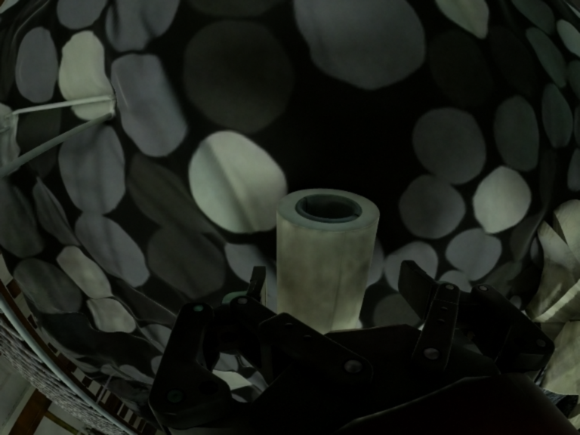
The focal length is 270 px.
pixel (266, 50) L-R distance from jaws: Left: 0.041 meters
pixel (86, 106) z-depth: 0.199 meters
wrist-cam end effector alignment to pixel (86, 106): Left: 0.230 meters / up: 0.133 meters
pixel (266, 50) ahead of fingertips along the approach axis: 0.012 meters
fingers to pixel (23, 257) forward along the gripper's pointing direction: 0.070 meters
